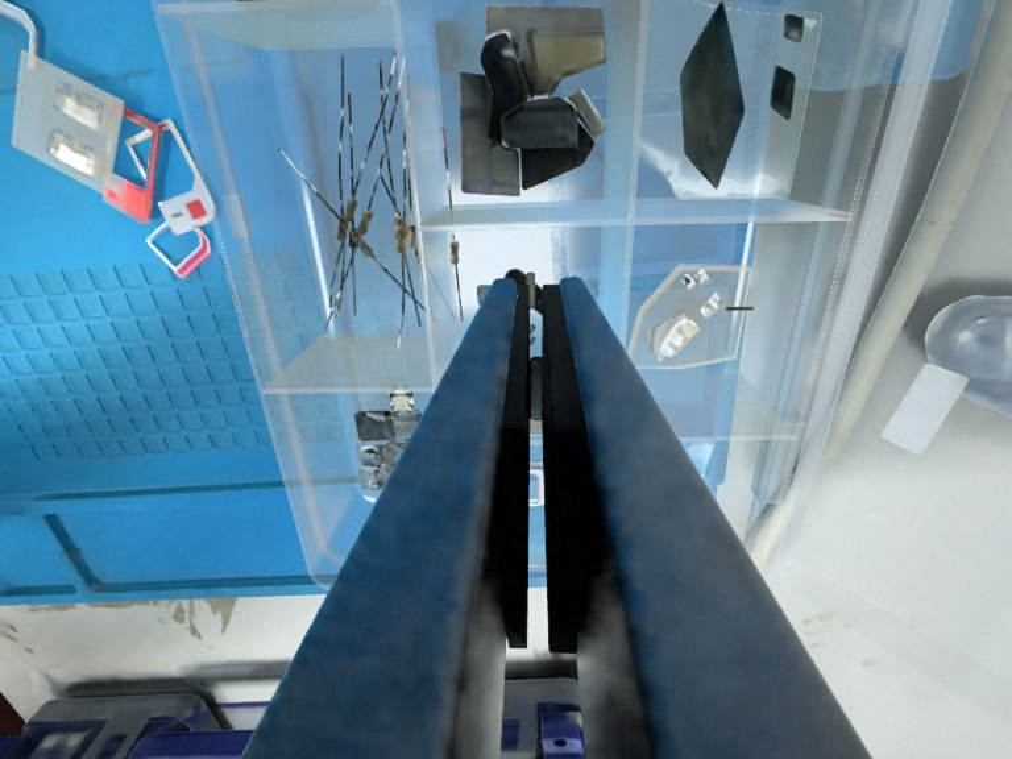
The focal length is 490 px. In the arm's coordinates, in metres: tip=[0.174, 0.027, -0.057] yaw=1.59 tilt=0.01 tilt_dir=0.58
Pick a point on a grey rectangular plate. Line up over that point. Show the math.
Grey rectangular plate: pixel (500, 177)
Where the gripper would land: (535, 306)
Gap right in the image ≈ -0.008 m
Gap up in the image ≈ 0.030 m
Image right, in the arm's axes = (cos(yaw), sin(yaw)) = (cos(1.59), sin(1.59)) = (-0.019, 1.000)
Image up, in the arm's axes = (-sin(yaw), cos(yaw)) = (-1.000, -0.019)
Move = gap right × image right + gap up × image up = -0.008 × (-0.019, 1.000) + 0.030 × (-1.000, -0.019) = (-0.030, -0.009) m
Target = tip + move = (0.174, 0.027) + (-0.030, -0.009) = (0.144, 0.018) m
Length of the move = √((-0.030)² + (-0.009)²) = 0.031 m
Already lined up (within 0.02 m)? 0.031 ≥ 0.02, so no
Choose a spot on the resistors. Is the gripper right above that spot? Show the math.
Resistors: pixel (363, 225)
Where the gripper would land: (535, 306)
Gap right in the image ≈ -0.036 m
Gap up in the image ≈ 0.023 m
Image right, in the arm's axes = (cos(yaw), sin(yaw)) = (cos(1.59), sin(1.59)) = (-0.019, 1.000)
Image up, in the arm's axes = (-sin(yaw), cos(yaw)) = (-1.000, -0.019)
Move = gap right × image right + gap up × image up = -0.036 × (-0.019, 1.000) + 0.023 × (-1.000, -0.019) = (-0.022, -0.036) m
Target = tip + move = (0.174, 0.027) + (-0.022, -0.036) = (0.152, -0.009) m
Length of the move = √((-0.022)² + (-0.036)²) = 0.042 m
Lined up (within 0.02 m)? 0.042 ≥ 0.02, so no
